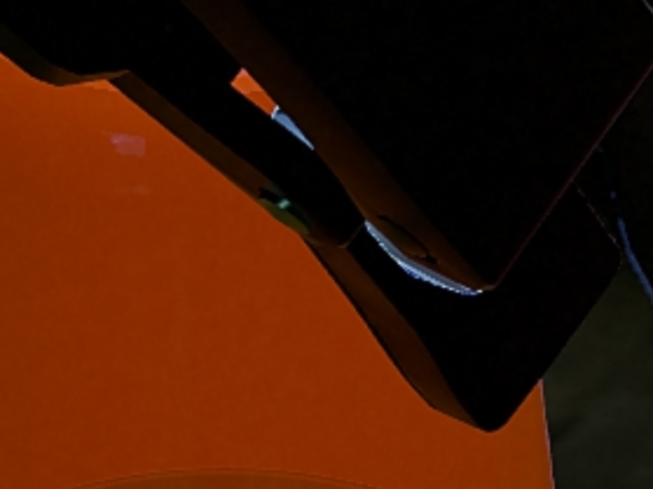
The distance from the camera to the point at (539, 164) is 40.0 cm.
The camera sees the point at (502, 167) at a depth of 39.7 cm.
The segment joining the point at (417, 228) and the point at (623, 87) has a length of 2.1 cm.
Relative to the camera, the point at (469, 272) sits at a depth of 40.0 cm.
